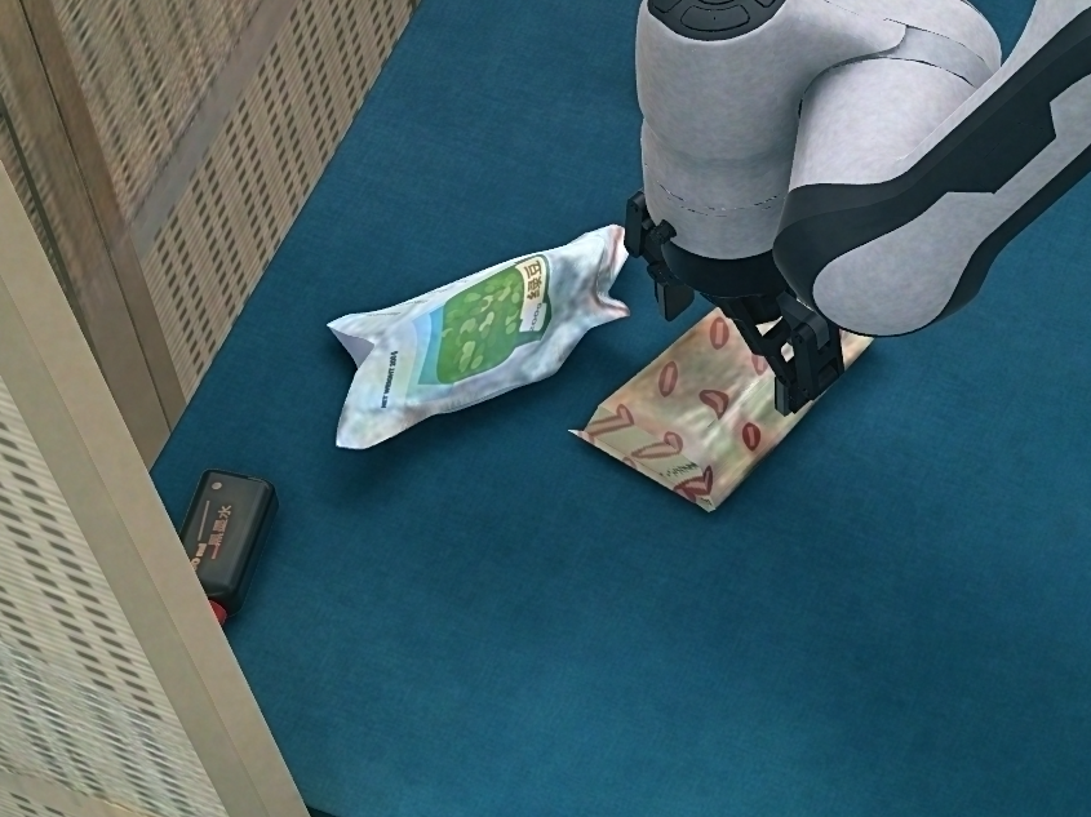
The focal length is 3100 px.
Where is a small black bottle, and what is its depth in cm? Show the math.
Location: (224, 529)
Opposite edges: (182, 525), (261, 554)
Size in pixels = sqrt((261 - 182)**2 + (554 - 525)**2) = 84 px
Actual size ~ 4.8 cm
Distance from the camera = focal length * actual size / size in pixels = 3100 * 4.8 / 84 = 177.1 cm
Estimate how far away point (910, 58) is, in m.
1.49
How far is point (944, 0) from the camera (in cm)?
151.0
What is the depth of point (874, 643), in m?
1.72
